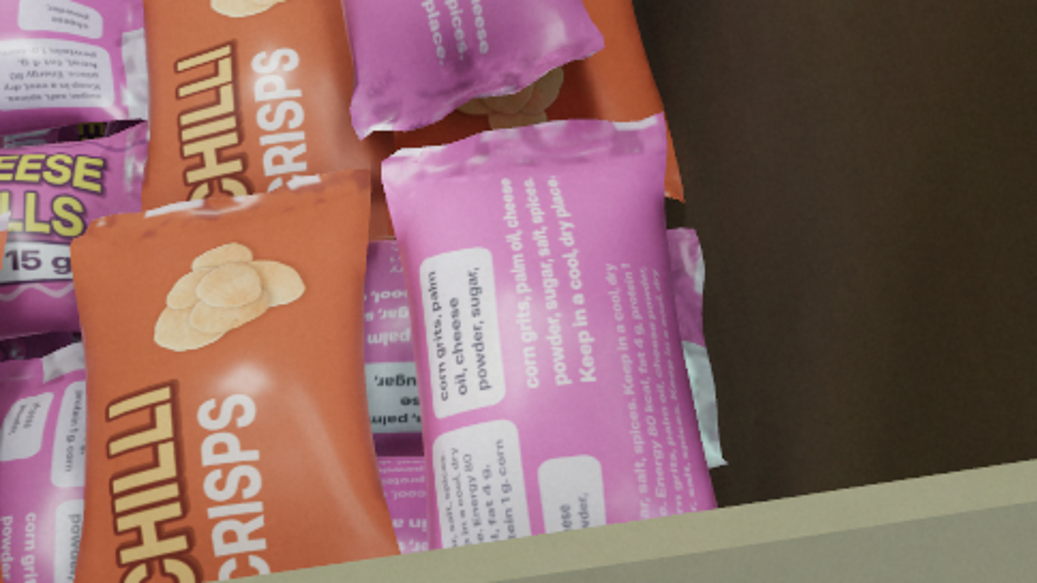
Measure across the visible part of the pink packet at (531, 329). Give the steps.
Actual span ≈ 6.4 cm
Endpoints: (413, 346), (676, 310)
Apparent span = √((676 - 413)² + (346 - 310)²) = 265 px
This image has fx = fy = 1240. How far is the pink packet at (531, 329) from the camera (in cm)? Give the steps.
Depth = focal length · actual span / apparent span = 1240 · 6.4 / 265 = 29.9 cm
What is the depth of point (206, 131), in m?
0.375
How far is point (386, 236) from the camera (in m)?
0.371
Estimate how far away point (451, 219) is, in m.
0.313
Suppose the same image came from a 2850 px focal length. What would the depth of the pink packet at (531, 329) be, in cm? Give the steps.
Depth = focal length · actual span / apparent span = 2850 · 6.4 / 265 = 68.8 cm
